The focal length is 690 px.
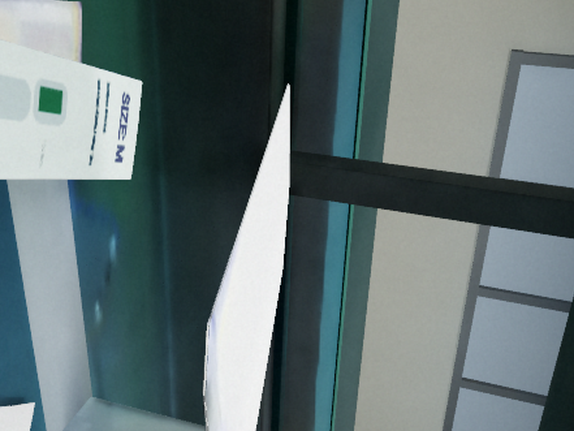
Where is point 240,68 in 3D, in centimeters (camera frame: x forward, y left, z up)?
(66.9, 4.5, 14.2)

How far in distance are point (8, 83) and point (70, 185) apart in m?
0.177

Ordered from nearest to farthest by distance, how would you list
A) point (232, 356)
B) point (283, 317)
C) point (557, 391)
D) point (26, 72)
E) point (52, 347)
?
point (232, 356), point (26, 72), point (52, 347), point (283, 317), point (557, 391)

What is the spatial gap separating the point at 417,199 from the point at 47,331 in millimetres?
473

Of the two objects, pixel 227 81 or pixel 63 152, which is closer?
pixel 63 152

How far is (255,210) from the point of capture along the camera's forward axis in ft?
0.535

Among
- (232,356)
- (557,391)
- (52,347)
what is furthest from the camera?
(557,391)

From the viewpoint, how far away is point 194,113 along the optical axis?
58.1 cm

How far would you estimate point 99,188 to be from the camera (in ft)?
1.474

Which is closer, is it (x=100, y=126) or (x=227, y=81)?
(x=100, y=126)

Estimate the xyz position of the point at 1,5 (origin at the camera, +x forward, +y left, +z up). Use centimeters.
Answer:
(29.5, 12.4, 9.1)

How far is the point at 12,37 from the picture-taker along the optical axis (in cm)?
30.5

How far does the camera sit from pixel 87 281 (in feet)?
1.487

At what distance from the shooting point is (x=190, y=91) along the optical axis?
566 mm

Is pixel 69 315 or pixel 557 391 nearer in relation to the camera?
pixel 69 315

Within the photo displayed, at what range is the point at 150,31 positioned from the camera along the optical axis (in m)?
0.483

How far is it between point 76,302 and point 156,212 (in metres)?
0.121

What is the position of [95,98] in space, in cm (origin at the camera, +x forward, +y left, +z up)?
(30.2, 8.4, 5.2)

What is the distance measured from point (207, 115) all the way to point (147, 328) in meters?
0.193

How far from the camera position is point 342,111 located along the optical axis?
43.93 inches

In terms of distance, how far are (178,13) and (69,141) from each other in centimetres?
26.5

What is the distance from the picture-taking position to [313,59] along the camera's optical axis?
0.880m

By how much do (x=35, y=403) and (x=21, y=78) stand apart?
9.24 inches
